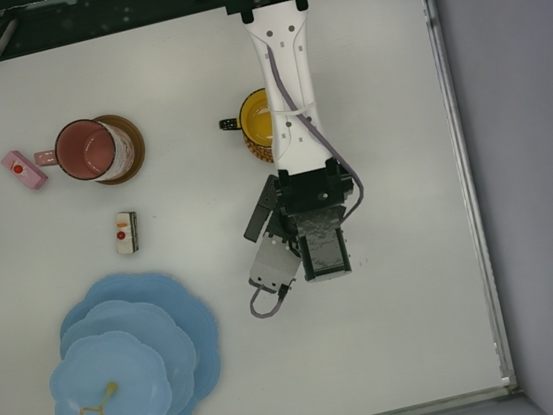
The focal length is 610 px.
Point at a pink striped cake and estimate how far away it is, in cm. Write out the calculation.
Position in the image: (32, 171)
Endpoints: (6, 154), (42, 185)
Apparent size = sqrt((42 - 6)**2 + (185 - 154)**2) = 48 px
Actual size ~ 7.2 cm
Distance = focal length * actual size / apparent size = 610 * 7.2 / 48 = 91.5 cm
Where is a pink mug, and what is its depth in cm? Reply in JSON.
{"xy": [89, 148], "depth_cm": 97.8}
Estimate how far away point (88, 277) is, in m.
1.003
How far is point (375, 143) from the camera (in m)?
0.988
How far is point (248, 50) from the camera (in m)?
0.982
